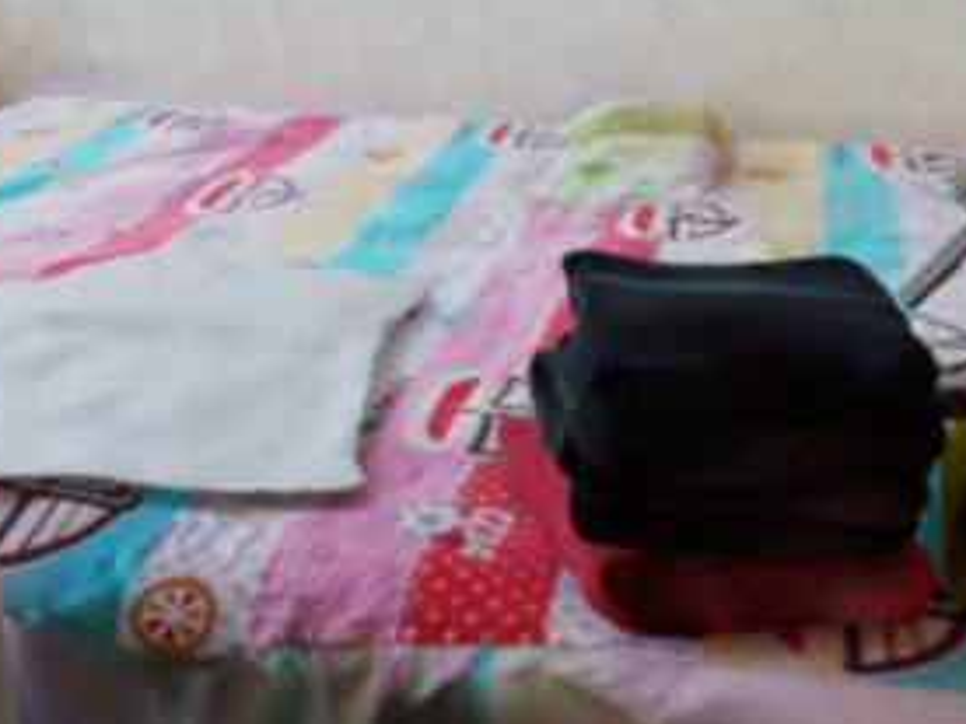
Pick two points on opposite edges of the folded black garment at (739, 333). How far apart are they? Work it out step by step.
Real span: about 21.2 cm
Endpoints: (574, 329), (920, 339)
Apparent span = sqrt((920 - 574)^2 + (339 - 329)^2) = 346 px
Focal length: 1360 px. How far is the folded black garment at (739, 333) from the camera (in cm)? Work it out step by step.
Depth = focal length * real span / apparent span = 1360 * 21.2 / 346 = 83.3 cm
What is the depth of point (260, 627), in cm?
91.2
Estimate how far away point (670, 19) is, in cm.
222.1
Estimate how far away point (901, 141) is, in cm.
218.1
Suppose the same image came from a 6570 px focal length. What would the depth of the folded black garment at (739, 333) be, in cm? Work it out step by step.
Depth = focal length * real span / apparent span = 6570 * 21.2 / 346 = 402.6 cm
